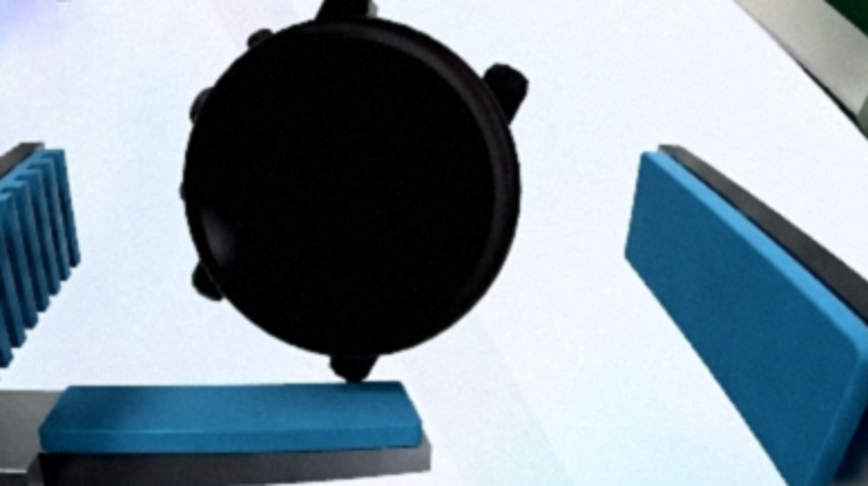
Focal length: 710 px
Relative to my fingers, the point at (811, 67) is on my right.
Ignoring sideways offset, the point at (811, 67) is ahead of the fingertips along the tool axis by 13.9 centimeters.
